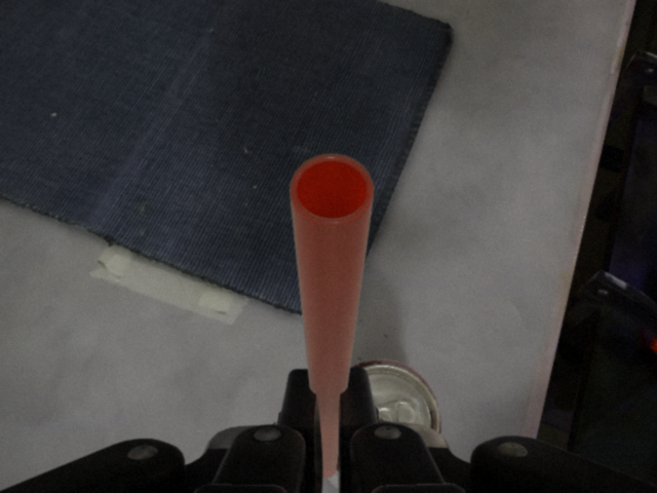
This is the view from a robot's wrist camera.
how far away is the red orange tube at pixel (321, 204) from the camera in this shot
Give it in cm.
The range from the camera to the red orange tube at pixel (321, 204) is 6.5cm.
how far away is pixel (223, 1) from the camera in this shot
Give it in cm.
The range from the camera to pixel (223, 1) is 56.4cm.
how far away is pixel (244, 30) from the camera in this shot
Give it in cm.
The range from the camera to pixel (244, 30) is 54.9cm.
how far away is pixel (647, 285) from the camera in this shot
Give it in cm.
The range from the camera to pixel (647, 285) is 47.5cm.
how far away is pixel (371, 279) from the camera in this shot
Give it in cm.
The range from the camera to pixel (371, 279) is 44.6cm.
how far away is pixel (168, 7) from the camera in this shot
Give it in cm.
The range from the camera to pixel (168, 7) is 55.9cm.
